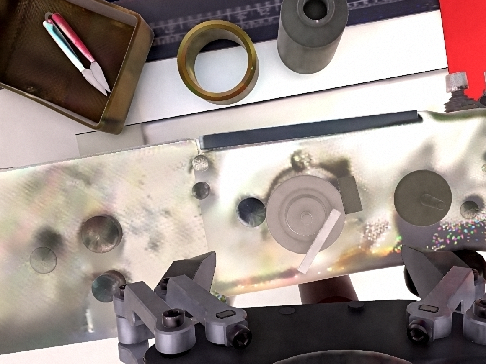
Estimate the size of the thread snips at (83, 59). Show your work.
Physical size ≈ 10.6 cm
Edge pixels: (46, 13), (109, 92)
Apparent size = sqrt((109 - 46)^2 + (92 - 13)^2) = 101 px
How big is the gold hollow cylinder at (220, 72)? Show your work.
Physical size ≈ 8.2 cm
Edge pixels: (204, 22), (231, 104)
Apparent size = sqrt((231 - 204)^2 + (104 - 22)^2) = 86 px
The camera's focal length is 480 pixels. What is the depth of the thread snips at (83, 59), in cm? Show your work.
Depth = focal length * physical size / apparent size = 480 * 10.6 / 101 = 50.4 cm
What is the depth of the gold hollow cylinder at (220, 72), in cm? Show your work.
Depth = focal length * physical size / apparent size = 480 * 8.2 / 86 = 45.8 cm
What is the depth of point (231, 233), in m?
0.295
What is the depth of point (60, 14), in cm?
50.4
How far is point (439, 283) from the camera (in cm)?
13.8
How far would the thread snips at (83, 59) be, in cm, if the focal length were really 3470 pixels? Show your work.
Depth = focal length * physical size / apparent size = 3470 * 10.6 / 101 = 364.2 cm
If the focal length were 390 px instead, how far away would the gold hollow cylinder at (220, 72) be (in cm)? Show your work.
Depth = focal length * physical size / apparent size = 390 * 8.2 / 86 = 37.2 cm
